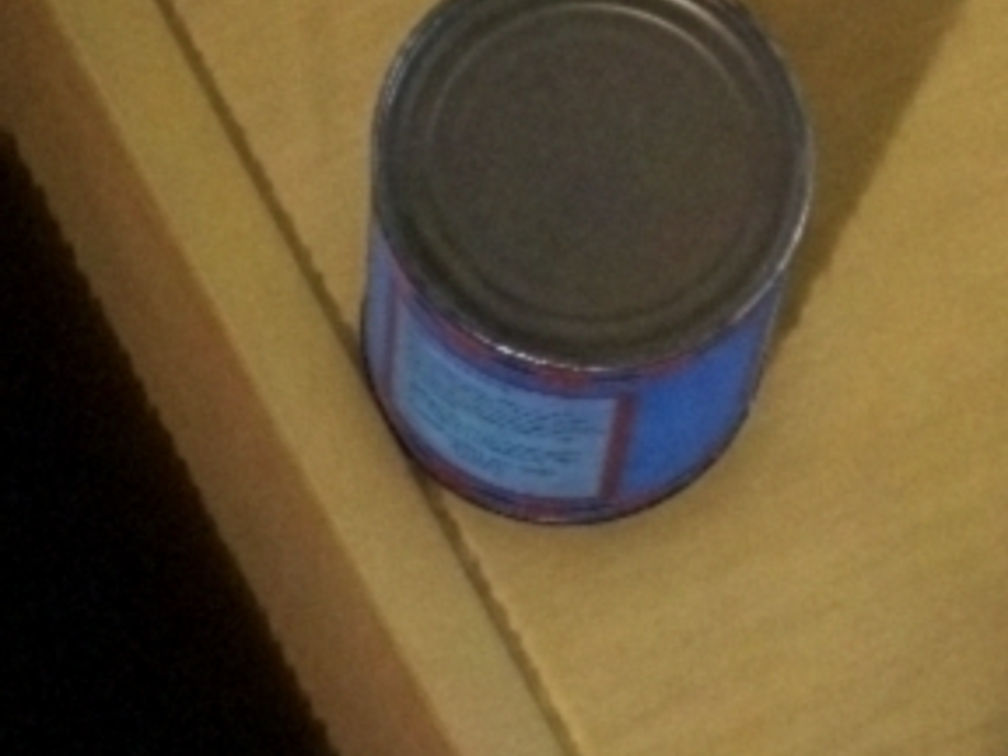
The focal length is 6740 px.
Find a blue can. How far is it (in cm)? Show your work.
Position in the image: (635, 169)
Opposite edges: (367, 222), (794, 247)
Size in pixels = √((794 - 367)² + (247 - 222)²) = 428 px
Actual size ≈ 7.2 cm
Distance from the camera = focal length × actual size / size in pixels = 6740 × 7.2 / 428 = 113.4 cm
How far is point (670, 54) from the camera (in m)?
1.15
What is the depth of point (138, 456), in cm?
150.2
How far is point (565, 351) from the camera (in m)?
1.13
